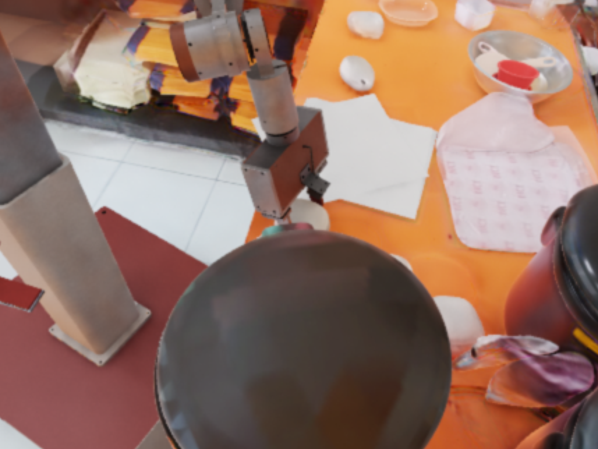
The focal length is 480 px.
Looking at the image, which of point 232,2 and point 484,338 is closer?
point 484,338

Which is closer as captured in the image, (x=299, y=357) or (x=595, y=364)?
(x=299, y=357)

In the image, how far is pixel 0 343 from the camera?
49.86 inches

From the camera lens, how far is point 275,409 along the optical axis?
379 millimetres

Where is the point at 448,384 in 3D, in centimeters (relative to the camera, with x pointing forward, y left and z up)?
(41.9, -13.5, -14.3)

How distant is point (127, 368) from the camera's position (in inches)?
48.57

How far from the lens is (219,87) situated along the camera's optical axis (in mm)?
1879

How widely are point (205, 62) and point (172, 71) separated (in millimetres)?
1456

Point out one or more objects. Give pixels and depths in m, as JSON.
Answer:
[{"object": "rice cooker", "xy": [343, 333], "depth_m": 0.416}, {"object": "white paper sheets", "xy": [392, 162], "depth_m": 0.918}, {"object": "white square tub", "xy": [469, 7], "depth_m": 1.279}, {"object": "steel bowl", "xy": [559, 74], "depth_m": 1.055}]

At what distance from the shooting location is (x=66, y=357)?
1248 millimetres

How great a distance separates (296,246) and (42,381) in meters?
1.005

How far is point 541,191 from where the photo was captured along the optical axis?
2.922 feet

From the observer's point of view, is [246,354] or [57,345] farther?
[57,345]

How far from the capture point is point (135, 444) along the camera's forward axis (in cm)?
112.5

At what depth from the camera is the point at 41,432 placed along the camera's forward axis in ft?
3.732

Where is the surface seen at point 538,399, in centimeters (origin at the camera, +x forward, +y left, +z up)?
(57.0, -29.9, -21.8)

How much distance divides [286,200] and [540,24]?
1042 mm

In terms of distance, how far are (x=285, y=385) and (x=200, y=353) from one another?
0.080 meters
